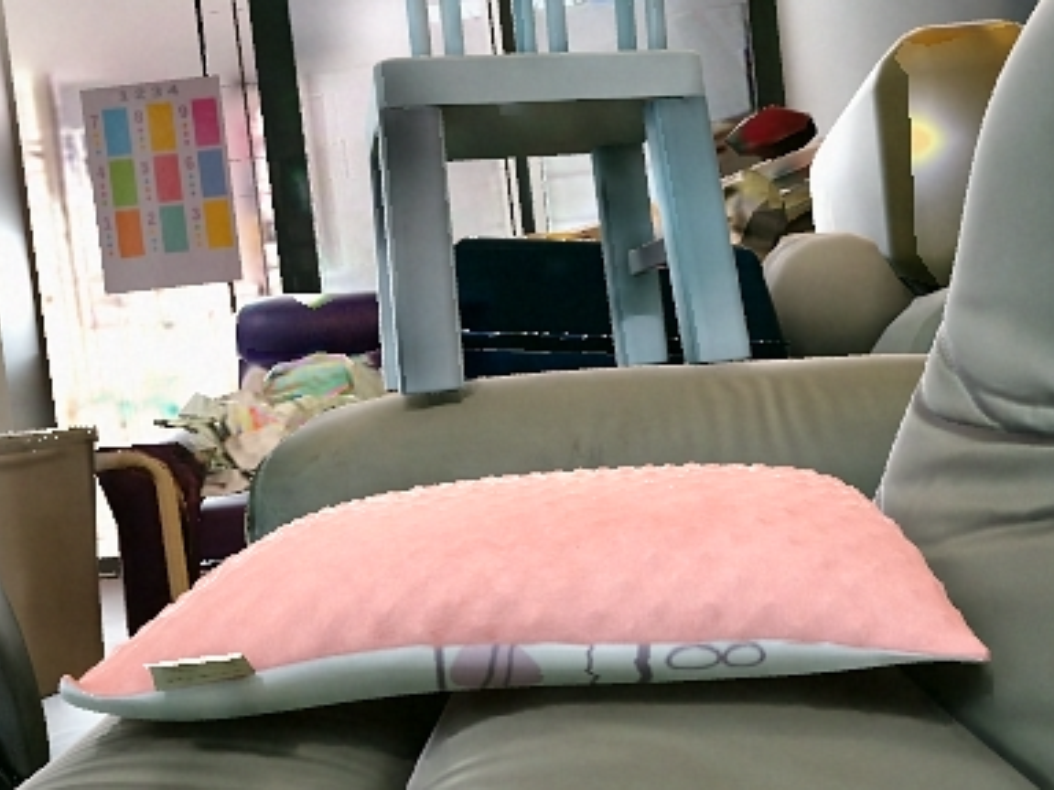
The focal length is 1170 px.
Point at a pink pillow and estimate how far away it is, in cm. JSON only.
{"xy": [717, 555], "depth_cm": 57.7}
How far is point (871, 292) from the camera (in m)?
1.559
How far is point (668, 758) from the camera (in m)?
0.522
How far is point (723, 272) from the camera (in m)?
1.069
